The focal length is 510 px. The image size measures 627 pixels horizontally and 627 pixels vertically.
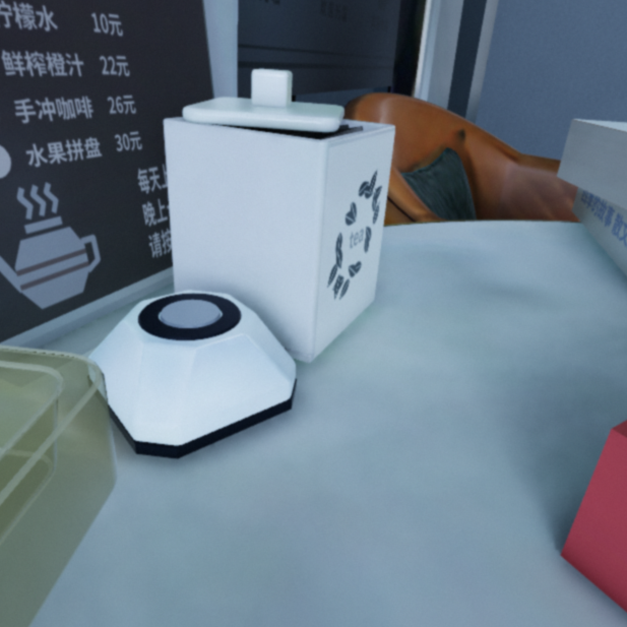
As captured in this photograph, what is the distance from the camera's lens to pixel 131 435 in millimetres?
152

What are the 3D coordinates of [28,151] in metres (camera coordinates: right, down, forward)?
(-0.103, -0.058, 0.185)

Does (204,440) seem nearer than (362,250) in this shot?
Yes

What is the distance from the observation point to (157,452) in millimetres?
151

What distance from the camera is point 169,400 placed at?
149 mm

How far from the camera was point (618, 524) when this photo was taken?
0.114m

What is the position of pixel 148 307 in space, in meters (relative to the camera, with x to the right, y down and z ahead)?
(-0.055, -0.002, 0.172)

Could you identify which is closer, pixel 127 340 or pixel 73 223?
pixel 127 340

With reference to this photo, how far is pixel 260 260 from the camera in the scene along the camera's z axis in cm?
19.2

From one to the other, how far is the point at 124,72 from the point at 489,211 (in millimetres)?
850

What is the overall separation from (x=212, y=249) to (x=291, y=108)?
0.064m

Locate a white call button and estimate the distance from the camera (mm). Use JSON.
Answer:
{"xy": [212, 341], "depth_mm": 156}

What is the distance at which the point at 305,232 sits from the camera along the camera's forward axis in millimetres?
179

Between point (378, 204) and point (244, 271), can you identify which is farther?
point (378, 204)

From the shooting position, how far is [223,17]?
0.315 m

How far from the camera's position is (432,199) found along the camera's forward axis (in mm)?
711

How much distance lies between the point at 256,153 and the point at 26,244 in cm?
9.2

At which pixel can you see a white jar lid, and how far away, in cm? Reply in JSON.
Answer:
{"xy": [273, 101], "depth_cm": 19.7}

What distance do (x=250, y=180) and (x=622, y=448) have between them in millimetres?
137
